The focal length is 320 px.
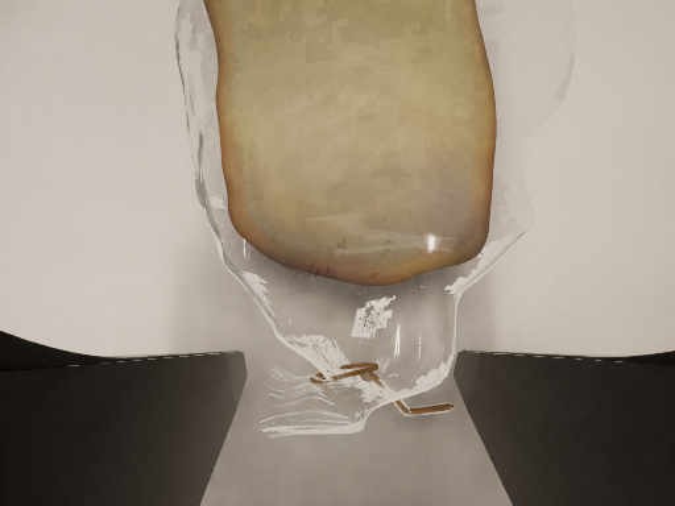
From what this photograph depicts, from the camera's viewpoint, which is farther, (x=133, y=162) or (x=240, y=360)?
(x=133, y=162)

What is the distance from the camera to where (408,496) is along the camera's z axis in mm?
124

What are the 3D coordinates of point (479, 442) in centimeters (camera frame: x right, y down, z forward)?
(5.4, 7.3, 12.4)

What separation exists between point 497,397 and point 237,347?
9.7cm

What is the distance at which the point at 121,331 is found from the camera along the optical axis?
13.8 centimetres

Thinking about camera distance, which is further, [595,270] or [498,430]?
[595,270]

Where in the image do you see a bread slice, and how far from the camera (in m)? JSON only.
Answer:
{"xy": [364, 216], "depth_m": 0.108}

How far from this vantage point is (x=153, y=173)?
14.6cm

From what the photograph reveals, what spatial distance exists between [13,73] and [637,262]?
11.49 inches

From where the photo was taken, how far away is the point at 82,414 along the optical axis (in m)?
0.044

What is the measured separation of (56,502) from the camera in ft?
0.133

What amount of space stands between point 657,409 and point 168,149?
0.173 metres

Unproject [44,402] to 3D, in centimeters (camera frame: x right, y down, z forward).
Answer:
(-3.5, 1.8, 3.9)

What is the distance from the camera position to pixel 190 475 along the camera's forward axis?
0.245 ft

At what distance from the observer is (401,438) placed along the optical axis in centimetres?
12.6

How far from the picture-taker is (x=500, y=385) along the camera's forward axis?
0.084m

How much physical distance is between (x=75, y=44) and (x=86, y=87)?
0.024m

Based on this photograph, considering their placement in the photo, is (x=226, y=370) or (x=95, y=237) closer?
(x=226, y=370)
